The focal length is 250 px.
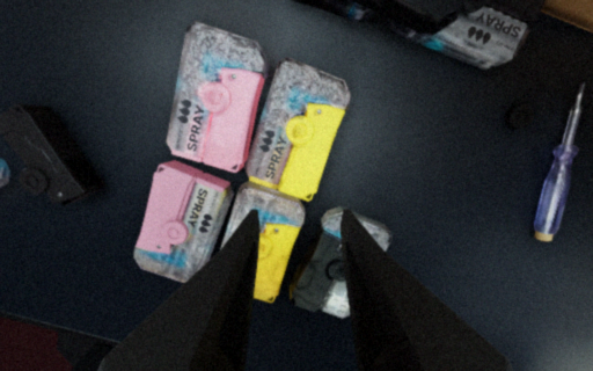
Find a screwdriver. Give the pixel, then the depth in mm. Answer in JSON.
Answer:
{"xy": [562, 165], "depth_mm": 200}

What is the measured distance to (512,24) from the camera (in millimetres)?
165

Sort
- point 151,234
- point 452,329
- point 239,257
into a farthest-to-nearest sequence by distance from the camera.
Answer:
point 151,234 > point 239,257 > point 452,329

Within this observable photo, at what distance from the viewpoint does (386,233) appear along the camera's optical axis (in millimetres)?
198

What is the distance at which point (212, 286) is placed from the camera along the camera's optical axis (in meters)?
0.070

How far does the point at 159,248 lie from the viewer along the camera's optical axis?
0.641ft

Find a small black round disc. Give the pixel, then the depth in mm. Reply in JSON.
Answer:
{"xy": [512, 118], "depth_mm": 197}

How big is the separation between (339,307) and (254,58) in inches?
8.20

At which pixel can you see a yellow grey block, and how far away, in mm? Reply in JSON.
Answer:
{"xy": [295, 157], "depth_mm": 181}

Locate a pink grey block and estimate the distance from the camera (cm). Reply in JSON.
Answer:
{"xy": [204, 103], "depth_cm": 17.0}

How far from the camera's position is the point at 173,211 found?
18.9cm

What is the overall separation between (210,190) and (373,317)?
0.139 m

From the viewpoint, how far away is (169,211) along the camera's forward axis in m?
0.189

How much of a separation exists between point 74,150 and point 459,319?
25.9cm

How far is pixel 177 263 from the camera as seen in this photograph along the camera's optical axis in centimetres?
20.0

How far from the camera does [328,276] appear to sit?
204 mm

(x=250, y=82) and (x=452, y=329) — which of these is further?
(x=250, y=82)

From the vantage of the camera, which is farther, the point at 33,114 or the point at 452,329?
the point at 33,114

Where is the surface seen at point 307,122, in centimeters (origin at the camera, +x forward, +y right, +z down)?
(17.4, 0.8, -4.5)

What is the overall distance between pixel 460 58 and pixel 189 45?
19.5cm

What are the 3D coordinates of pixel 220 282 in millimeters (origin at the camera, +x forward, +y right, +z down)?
(72, -22, 28)
